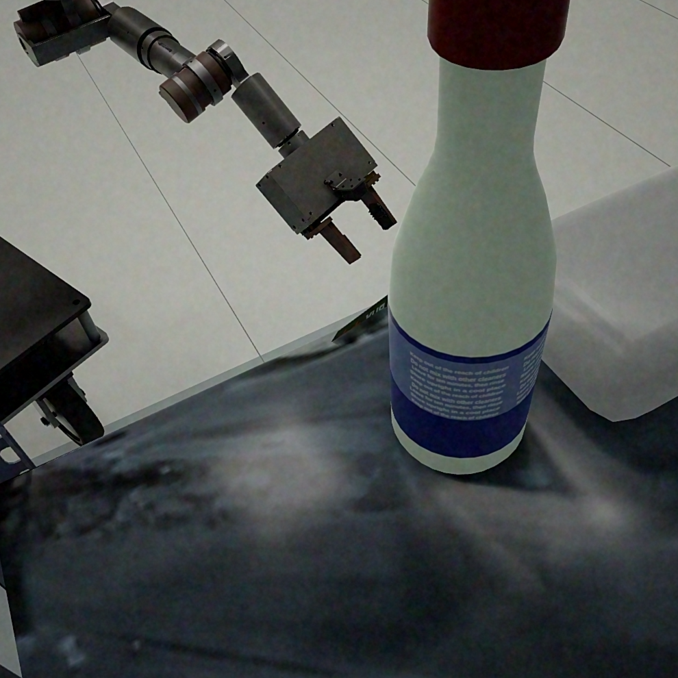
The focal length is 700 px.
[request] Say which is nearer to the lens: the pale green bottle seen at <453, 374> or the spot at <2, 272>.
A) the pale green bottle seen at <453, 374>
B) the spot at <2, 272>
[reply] A)
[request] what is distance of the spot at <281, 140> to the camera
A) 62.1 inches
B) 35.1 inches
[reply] B)
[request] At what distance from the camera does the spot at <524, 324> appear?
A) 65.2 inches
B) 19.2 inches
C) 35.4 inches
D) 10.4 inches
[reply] D)
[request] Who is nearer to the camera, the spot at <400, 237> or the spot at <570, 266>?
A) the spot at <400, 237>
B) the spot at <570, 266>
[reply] A)
